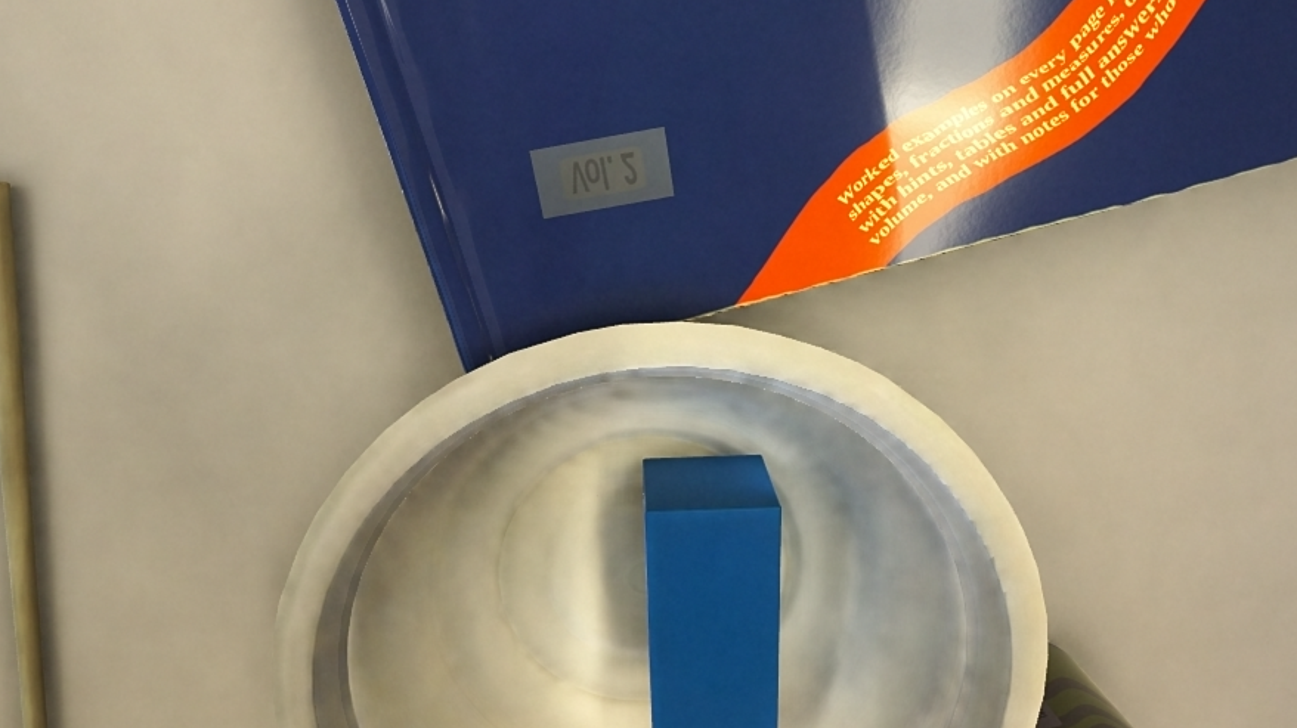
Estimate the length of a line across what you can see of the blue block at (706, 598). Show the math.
True size ≈ 3.0 cm
Edges: (647, 600), (779, 596)
Size in pixels = √((779 - 647)² + (600 - 596)²) = 132 px
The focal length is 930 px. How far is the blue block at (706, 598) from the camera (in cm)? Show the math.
Depth = focal length · true size / size in pixels = 930 · 3.0 / 132 = 21.1 cm
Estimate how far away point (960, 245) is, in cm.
17.9
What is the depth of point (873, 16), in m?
0.166
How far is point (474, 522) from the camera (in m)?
0.229
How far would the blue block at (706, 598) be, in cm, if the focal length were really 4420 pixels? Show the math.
Depth = focal length · true size / size in pixels = 4420 · 3.0 / 132 = 100.5 cm
